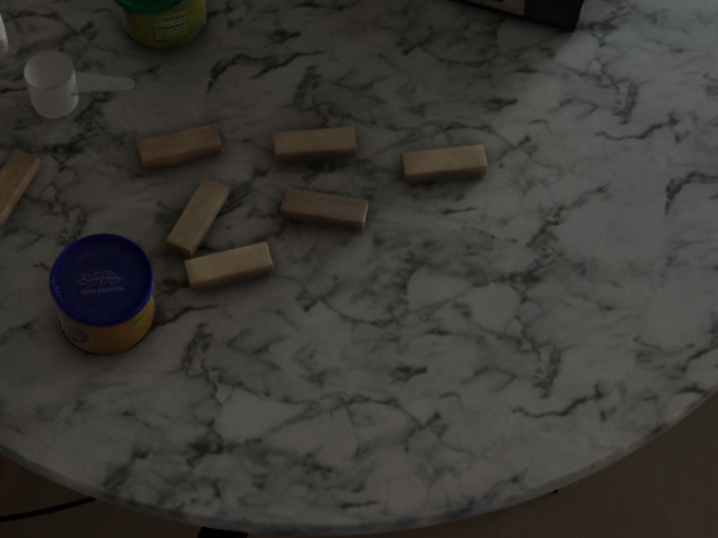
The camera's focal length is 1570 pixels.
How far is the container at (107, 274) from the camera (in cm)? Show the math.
Actual span ~ 8.7 cm
Edges: (50, 280), (153, 280)
Span in the image = 153 - 50 = 103 px
Distance from the camera = focal length * actual span / span in the image = 1570 * 8.7 / 103 = 132.6 cm
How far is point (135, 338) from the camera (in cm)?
135.4
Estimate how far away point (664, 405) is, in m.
1.313
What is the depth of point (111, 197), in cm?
144.5
